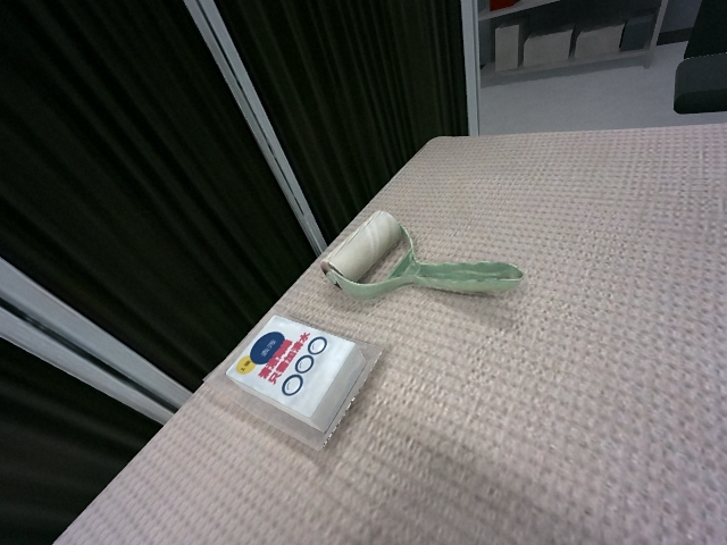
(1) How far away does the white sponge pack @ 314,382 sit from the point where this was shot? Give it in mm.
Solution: 249 mm
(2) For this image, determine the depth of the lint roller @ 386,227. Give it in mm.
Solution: 363 mm
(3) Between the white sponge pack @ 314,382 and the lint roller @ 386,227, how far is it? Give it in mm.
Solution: 193 mm
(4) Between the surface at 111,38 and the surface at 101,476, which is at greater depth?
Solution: The surface at 101,476
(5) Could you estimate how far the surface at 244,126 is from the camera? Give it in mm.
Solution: 607 mm
